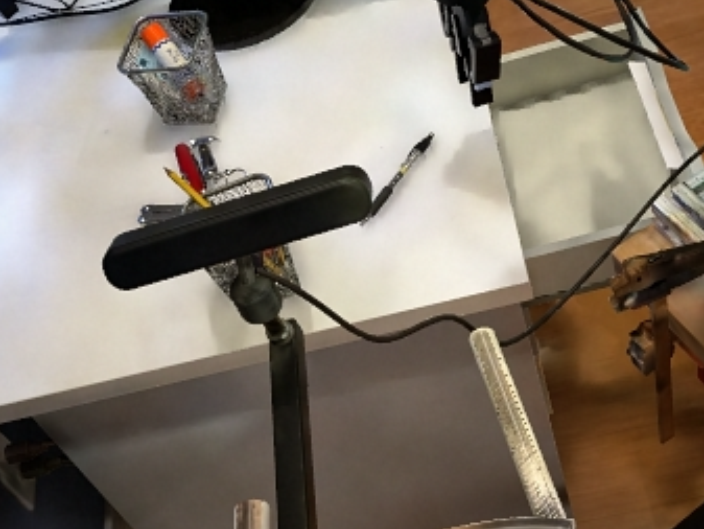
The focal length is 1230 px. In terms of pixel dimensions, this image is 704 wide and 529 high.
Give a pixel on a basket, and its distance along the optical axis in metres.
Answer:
(178,116), 1.491 metres

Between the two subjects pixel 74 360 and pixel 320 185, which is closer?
pixel 320 185

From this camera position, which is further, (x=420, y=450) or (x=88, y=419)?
(x=420, y=450)

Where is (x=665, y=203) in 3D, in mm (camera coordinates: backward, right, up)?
(-1140, 293, 57)

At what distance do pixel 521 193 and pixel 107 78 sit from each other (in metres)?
0.559

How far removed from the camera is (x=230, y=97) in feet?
4.983

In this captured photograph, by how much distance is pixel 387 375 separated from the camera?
1.446 meters

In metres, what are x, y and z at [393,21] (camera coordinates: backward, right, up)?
(-1.524, 0.052, 0.302)

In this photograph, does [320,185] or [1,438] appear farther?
[1,438]

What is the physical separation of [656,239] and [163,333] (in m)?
0.524

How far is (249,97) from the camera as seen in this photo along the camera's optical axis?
151.0cm

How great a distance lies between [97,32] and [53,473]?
0.654 m

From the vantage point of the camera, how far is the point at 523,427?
0.782 metres

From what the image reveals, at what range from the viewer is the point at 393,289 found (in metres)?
1.273

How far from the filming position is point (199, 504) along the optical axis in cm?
163.4

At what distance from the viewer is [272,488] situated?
162.1cm

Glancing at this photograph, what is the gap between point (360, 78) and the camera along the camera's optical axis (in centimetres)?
147.8

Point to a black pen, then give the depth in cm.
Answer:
(389, 185), 134.4 cm

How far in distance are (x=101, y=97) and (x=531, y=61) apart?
21.70 inches
